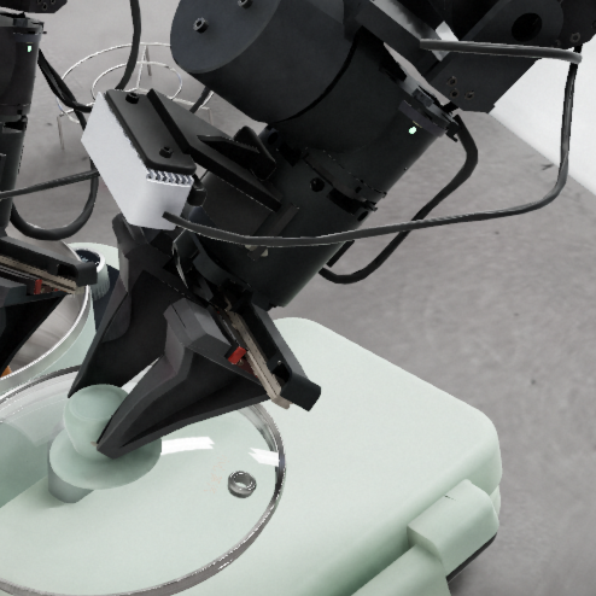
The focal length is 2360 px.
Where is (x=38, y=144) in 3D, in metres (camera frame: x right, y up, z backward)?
(-0.178, 0.105, -1.621)

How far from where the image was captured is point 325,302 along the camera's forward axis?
1.46 m

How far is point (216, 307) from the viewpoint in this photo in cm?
99.3

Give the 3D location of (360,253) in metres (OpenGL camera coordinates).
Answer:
(0.039, 0.028, -1.497)

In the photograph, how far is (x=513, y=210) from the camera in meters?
0.89

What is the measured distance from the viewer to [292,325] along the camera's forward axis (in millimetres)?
1299

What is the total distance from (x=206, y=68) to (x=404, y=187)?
63.9cm

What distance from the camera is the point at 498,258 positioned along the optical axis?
58.37 inches

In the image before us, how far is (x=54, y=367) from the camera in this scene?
3.992 feet

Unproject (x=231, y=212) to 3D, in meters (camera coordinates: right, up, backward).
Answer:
(-0.028, 0.035, -0.974)

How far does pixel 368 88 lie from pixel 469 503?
1.039 ft

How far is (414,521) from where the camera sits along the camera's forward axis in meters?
1.18

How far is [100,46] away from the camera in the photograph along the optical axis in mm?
1716

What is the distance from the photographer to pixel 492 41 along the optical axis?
0.94 m
